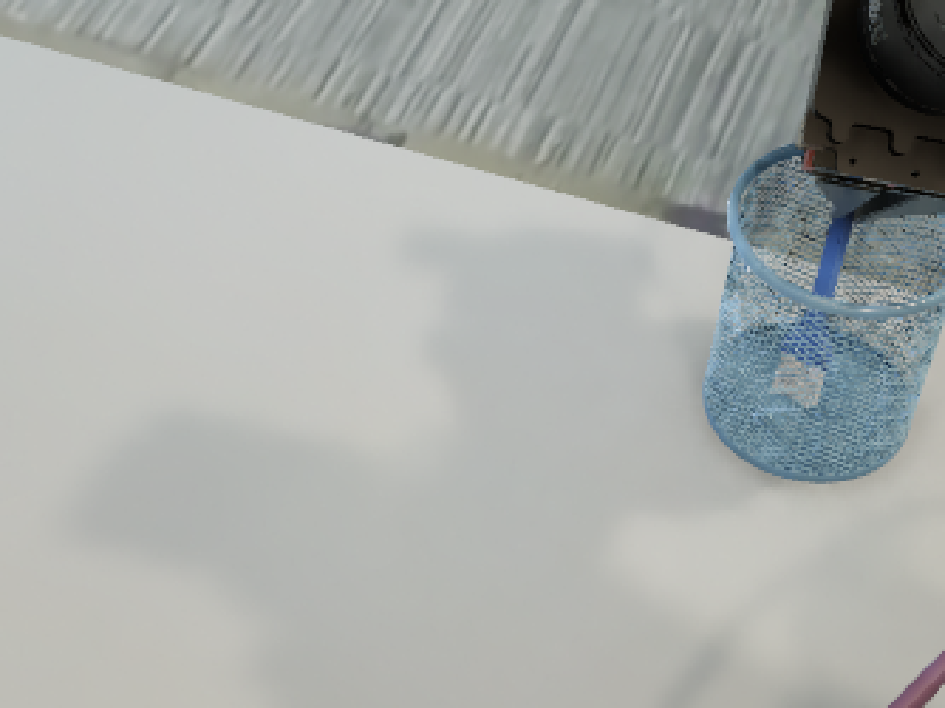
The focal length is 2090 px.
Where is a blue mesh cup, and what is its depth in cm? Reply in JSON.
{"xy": [850, 434], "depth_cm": 79.6}
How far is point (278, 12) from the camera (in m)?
2.631
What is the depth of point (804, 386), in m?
0.776
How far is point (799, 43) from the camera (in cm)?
262.8
